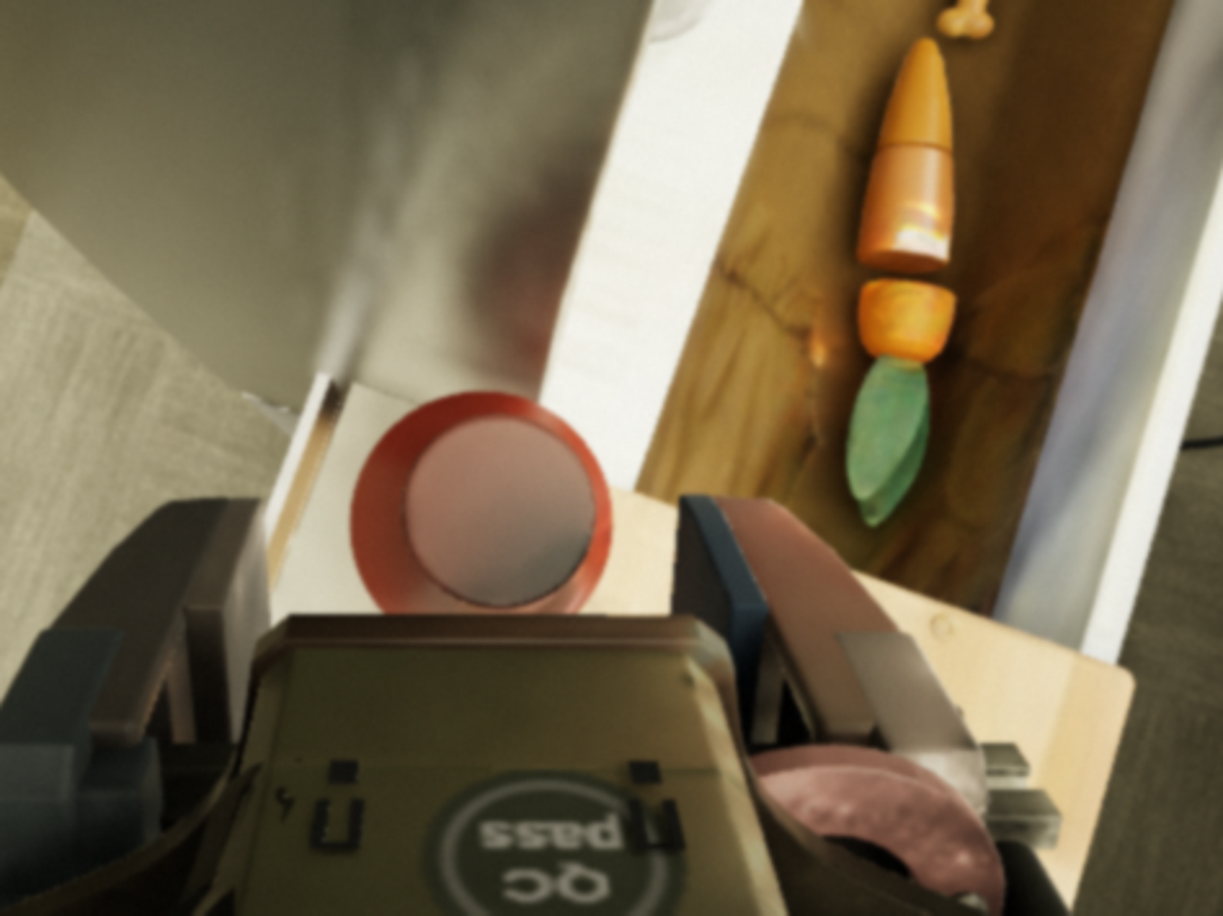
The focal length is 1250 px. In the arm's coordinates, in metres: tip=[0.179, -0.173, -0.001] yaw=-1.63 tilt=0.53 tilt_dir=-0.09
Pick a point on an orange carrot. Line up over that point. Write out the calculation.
Orange carrot: pixel (883, 406)
Going straight down, the gripper lands at: (455, 573)
Error right in the picture ~ 0.170 m
Error up in the picture ~ 0.060 m
Picture right, in the arm's axes = (cos(yaw), sin(yaw)) = (cos(-1.63), sin(-1.63)) = (-0.059, -0.998)
Picture up, in the arm's axes = (-sin(yaw), cos(yaw)) = (0.998, -0.059)
Move = error right * picture right + error up * picture up = 0.170 * (-0.059, -0.998) + 0.060 * (0.998, -0.059) = (0.050, -0.173) m
Goal = tip + move = (0.179, -0.173) + (0.050, -0.173) = (0.229, -0.346) m
Distance to move = sqrt(0.050**2 + (-0.173)**2) = 0.180 m
Lined up already (within 0.02 m)? 0.180 >= 0.02, so no
